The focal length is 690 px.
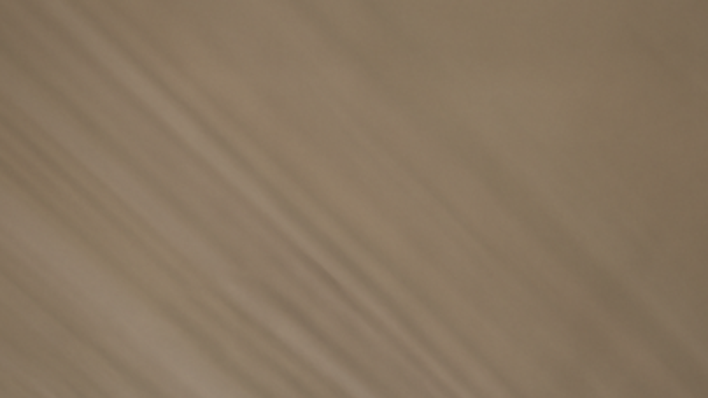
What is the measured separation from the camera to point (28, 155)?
0.12 m

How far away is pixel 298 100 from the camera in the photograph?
120 millimetres

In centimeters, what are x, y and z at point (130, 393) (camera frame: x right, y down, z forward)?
(-4.3, 3.8, 13.3)

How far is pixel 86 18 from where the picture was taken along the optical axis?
0.12 metres

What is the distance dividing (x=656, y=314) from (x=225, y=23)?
9.4cm

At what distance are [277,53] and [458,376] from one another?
0.07 metres

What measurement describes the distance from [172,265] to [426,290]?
0.155 ft

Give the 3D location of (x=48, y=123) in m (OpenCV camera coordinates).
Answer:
(-0.054, -0.013, 0.121)

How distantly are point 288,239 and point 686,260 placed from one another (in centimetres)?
7.2

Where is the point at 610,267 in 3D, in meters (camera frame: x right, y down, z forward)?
(0.047, 0.012, 0.127)

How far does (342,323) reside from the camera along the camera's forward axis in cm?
12.9

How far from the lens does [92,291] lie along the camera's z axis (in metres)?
0.13

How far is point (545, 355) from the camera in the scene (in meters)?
0.13

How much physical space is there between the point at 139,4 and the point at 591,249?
3.55 inches

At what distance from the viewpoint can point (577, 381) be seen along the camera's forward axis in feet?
0.43

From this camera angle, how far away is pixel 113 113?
120mm

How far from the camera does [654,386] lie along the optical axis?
5.22 inches

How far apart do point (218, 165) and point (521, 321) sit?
0.206 ft
